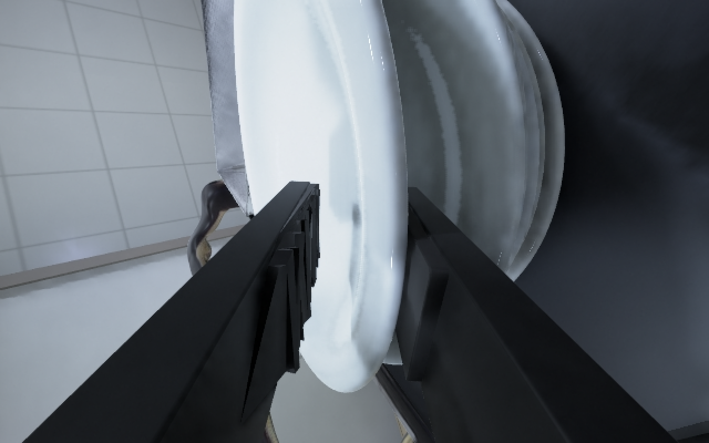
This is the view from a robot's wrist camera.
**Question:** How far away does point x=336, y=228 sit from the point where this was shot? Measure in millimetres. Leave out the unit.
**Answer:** 104

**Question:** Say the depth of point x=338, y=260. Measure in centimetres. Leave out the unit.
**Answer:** 10.6

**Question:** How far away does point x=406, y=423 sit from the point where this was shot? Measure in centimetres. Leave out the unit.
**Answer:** 21.9

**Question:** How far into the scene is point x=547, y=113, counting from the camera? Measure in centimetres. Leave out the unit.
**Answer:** 8.8

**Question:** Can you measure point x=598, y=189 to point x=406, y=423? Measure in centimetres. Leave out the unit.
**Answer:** 23.4

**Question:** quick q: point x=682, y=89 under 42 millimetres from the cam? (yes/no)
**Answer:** no

